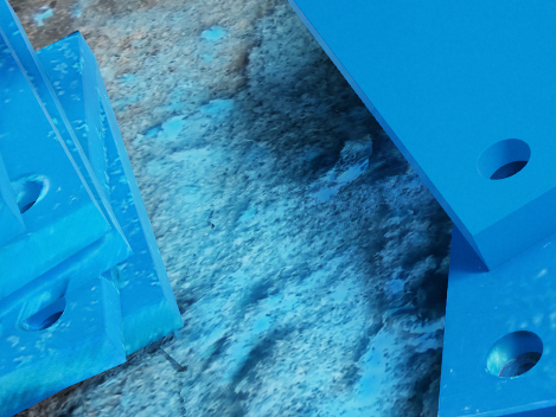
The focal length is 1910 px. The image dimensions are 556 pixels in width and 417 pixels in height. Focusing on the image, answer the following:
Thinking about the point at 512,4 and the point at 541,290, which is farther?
the point at 512,4

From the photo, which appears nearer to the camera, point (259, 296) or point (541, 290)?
point (541, 290)

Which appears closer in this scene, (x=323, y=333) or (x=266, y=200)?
(x=323, y=333)

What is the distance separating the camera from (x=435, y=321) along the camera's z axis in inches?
55.19

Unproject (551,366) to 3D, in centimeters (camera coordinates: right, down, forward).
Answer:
(17.5, 10.1, 122.0)

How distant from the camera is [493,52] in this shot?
1.414 m

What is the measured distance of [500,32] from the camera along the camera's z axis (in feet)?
4.684

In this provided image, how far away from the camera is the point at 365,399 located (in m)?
1.385

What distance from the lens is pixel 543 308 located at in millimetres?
1260

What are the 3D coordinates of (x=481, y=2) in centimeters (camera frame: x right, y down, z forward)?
(15.7, -15.8, 146.4)

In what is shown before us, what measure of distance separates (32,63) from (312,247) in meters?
0.328

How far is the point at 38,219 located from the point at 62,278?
2.29 inches

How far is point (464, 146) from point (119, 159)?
0.407 meters

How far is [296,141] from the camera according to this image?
65.13 inches

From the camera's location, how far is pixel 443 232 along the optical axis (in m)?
1.467

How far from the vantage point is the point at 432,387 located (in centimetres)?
136.7

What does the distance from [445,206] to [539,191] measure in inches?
3.37

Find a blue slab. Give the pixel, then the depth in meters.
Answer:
(94, 338), 1.443 meters
